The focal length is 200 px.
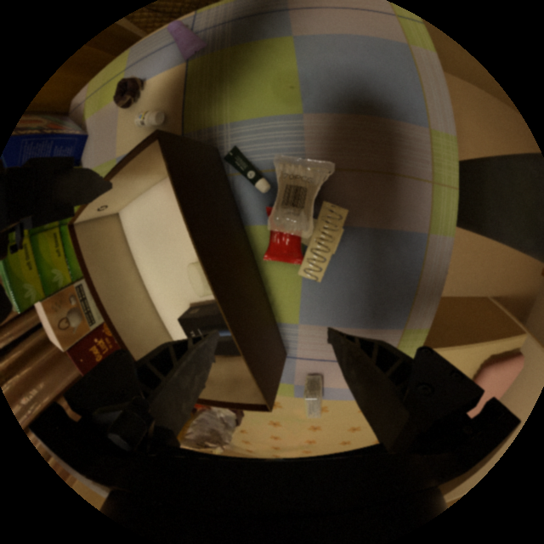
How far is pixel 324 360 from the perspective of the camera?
0.320m

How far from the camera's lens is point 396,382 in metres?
0.064

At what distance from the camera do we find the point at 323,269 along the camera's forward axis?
211 millimetres

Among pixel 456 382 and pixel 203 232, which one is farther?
pixel 203 232

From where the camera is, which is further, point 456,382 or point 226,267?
point 226,267

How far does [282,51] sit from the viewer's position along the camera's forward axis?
0.159 metres

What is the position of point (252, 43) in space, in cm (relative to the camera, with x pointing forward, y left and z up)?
(15.8, 2.8, 33.1)

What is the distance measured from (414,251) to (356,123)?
0.181 m

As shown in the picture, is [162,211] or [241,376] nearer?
[162,211]

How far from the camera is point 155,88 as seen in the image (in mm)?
204

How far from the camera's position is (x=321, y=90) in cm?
17.7

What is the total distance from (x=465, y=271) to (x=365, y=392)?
4.411 ft

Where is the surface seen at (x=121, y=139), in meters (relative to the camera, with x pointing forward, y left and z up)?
(0.249, 0.283, 0.248)

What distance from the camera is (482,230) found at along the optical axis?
17.3cm

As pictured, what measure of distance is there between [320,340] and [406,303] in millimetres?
146

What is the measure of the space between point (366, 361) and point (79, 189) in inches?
7.09

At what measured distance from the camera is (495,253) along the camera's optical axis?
0.713 meters
